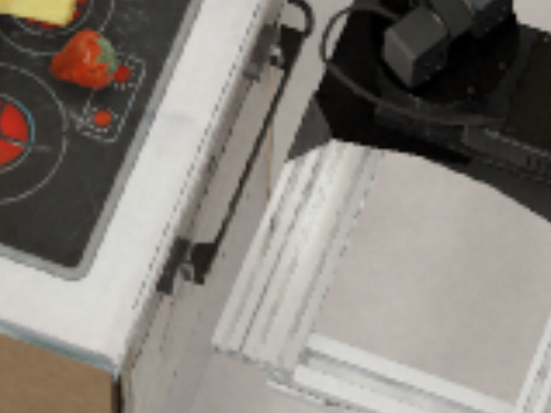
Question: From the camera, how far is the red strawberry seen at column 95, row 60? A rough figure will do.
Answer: Around 3.9 meters.

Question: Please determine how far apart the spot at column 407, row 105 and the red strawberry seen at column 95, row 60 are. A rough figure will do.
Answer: Around 0.2 meters.

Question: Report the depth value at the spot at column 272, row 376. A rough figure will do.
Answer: Around 3.8 meters.

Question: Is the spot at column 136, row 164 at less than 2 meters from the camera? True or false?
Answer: False.

